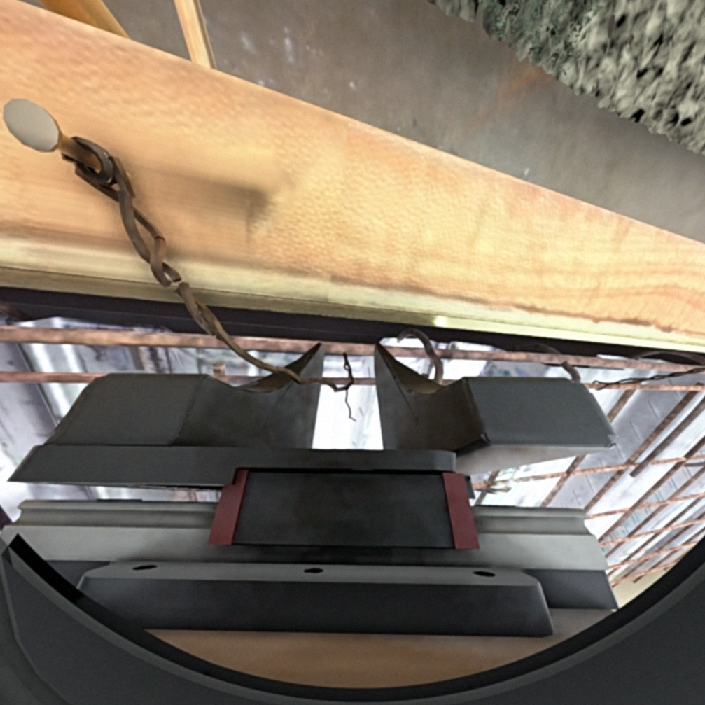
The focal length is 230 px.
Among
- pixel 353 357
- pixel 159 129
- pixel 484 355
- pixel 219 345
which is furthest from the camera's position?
pixel 484 355

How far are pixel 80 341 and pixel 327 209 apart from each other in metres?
0.176

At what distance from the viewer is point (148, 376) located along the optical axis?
37 mm

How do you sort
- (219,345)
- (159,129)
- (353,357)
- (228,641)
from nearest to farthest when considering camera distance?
(228,641)
(159,129)
(219,345)
(353,357)

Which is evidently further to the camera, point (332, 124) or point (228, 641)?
point (332, 124)

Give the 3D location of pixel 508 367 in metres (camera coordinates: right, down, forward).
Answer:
(0.186, 0.018, 0.271)

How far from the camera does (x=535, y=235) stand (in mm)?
78

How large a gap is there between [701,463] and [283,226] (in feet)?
2.653

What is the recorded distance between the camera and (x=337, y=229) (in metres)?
0.064

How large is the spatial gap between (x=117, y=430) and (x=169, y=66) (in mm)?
69

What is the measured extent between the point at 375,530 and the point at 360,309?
0.198 feet

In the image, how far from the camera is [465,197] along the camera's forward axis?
0.068m

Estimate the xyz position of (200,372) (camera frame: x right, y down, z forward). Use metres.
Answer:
(-0.112, 0.014, 0.169)

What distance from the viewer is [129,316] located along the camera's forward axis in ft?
0.855

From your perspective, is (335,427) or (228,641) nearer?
(228,641)

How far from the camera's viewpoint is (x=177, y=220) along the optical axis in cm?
5.6

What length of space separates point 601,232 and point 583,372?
0.849 feet

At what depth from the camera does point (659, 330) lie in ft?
0.373

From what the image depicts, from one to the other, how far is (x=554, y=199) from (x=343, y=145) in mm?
70

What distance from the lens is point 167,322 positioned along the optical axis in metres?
0.271

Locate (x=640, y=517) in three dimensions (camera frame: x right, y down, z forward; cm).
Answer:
(77.6, 44.3, 60.9)

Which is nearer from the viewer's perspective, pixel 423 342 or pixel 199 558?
pixel 199 558

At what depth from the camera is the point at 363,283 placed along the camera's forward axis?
72 millimetres
